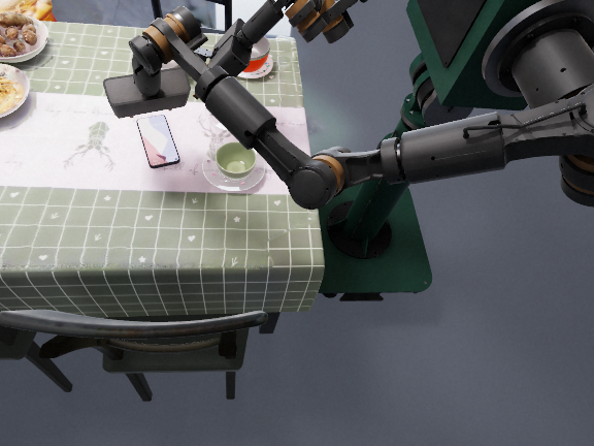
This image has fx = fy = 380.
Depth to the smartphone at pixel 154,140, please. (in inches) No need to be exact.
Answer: approx. 35 inches
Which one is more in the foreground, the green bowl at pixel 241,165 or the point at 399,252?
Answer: the green bowl at pixel 241,165
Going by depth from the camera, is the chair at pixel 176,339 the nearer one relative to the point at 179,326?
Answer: no
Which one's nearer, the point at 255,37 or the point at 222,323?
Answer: the point at 222,323
